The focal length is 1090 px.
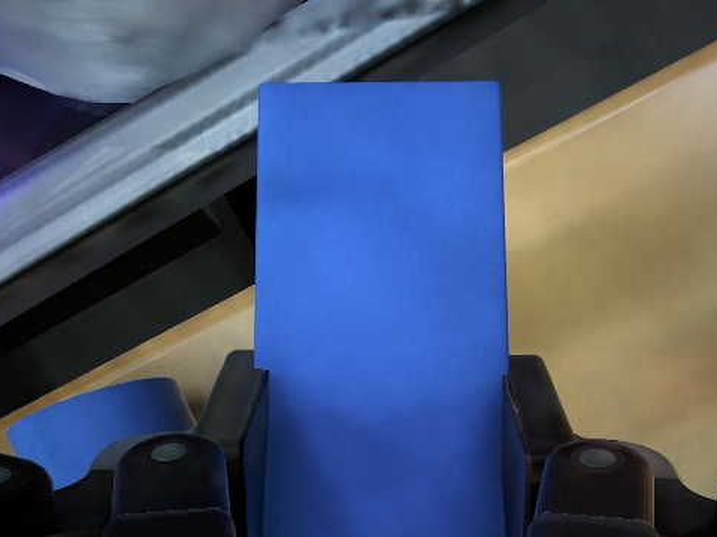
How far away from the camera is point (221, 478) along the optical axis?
0.116 m

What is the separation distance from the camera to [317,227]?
0.159 m

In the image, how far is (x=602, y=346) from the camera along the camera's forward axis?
0.258m

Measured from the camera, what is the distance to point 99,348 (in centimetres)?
129.8

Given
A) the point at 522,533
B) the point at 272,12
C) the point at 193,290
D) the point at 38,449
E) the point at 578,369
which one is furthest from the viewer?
the point at 193,290

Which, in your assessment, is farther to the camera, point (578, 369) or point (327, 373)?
point (578, 369)

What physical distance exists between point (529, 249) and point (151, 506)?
16.8 cm

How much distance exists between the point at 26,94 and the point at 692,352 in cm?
25.4

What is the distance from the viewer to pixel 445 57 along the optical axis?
393mm

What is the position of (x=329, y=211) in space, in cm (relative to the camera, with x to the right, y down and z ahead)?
(-0.4, -0.8, 15.9)

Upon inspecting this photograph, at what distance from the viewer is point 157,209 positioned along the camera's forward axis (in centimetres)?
37.2

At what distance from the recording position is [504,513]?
151 mm

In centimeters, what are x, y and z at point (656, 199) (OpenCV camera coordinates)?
(7.3, -1.7, 26.3)

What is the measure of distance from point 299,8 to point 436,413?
23.9 centimetres

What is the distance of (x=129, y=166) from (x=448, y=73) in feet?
3.322

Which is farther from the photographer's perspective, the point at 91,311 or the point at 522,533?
the point at 91,311

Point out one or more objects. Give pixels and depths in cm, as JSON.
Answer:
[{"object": "blue block", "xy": [423, 203], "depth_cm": 15.9}]

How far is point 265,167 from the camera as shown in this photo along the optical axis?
160mm
